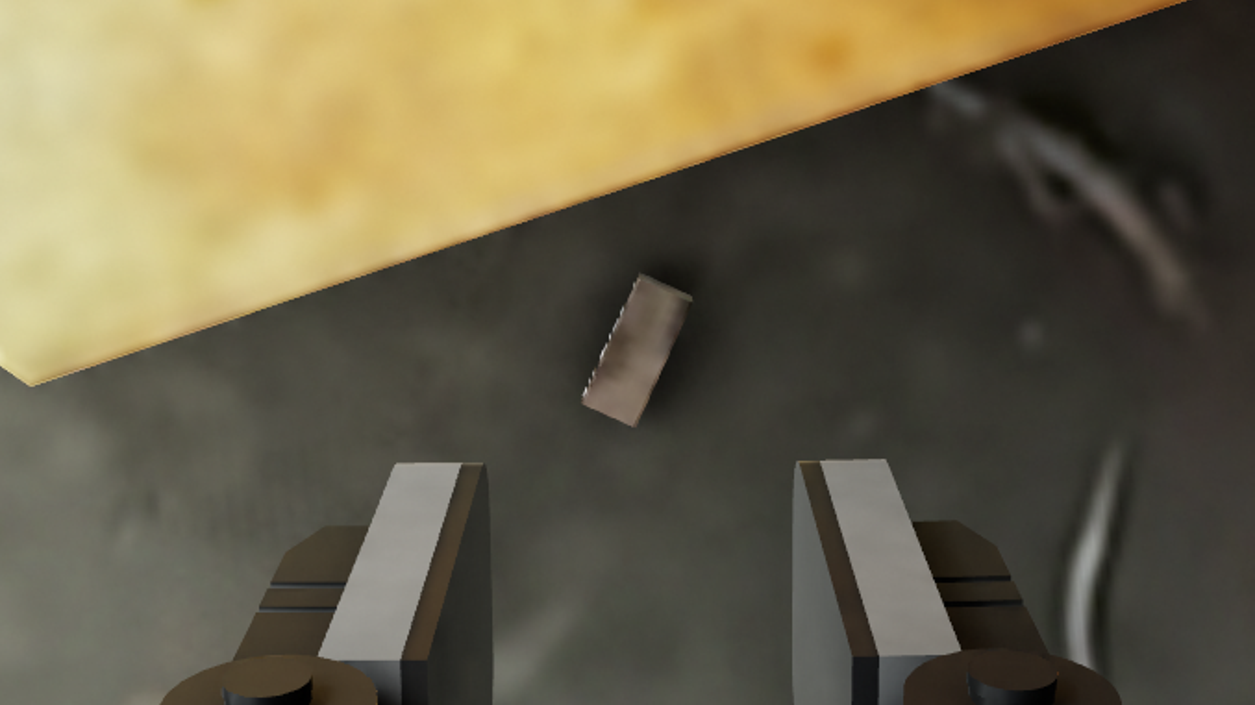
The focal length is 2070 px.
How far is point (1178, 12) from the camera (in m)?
0.210
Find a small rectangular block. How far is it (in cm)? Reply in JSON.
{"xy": [628, 389], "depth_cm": 20.6}
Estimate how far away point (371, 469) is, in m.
0.213
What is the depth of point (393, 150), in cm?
16.1
